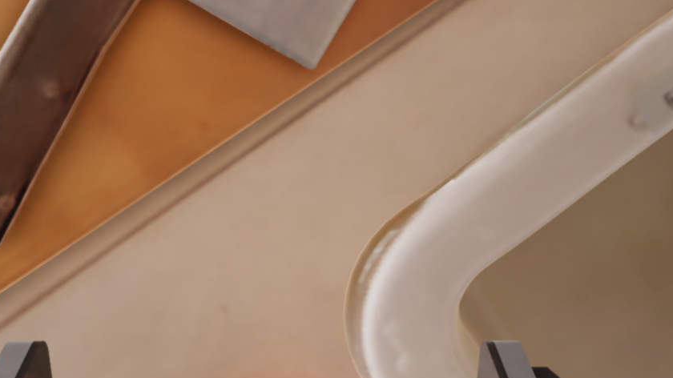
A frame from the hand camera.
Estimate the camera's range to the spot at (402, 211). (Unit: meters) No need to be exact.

0.35 m

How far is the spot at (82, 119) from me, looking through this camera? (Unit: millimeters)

340 mm

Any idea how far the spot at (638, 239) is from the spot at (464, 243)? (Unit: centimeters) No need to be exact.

21 cm

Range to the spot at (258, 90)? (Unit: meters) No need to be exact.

0.35 m

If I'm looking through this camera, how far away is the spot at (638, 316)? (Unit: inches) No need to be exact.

20 in

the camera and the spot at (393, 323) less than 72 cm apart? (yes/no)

yes

